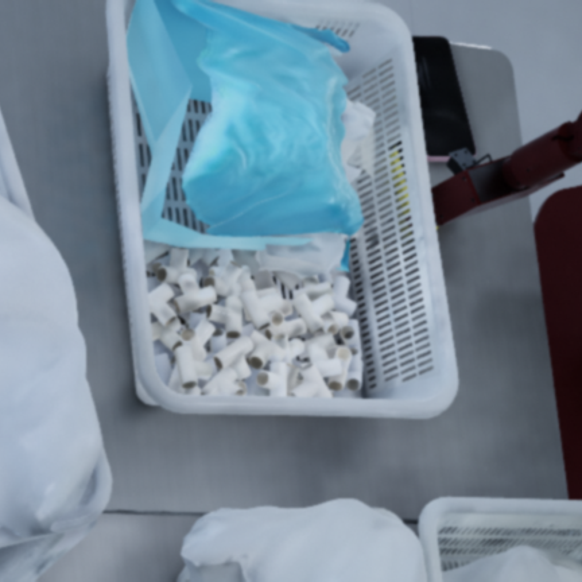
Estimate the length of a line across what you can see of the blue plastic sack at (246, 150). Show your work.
Real size ~ 26.3 cm
Opposite edges: (235, 8), (254, 250)
Apparent size = sqrt((254 - 235)**2 + (250 - 8)**2) = 243 px
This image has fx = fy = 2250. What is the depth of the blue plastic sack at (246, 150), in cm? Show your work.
Distance from the camera = focal length * real size / apparent size = 2250 * 26.3 / 243 = 243.5 cm
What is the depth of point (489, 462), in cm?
257.8
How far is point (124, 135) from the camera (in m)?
2.356
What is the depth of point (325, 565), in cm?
227.1
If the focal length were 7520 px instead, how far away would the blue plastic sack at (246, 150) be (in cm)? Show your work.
Distance from the camera = focal length * real size / apparent size = 7520 * 26.3 / 243 = 813.9 cm
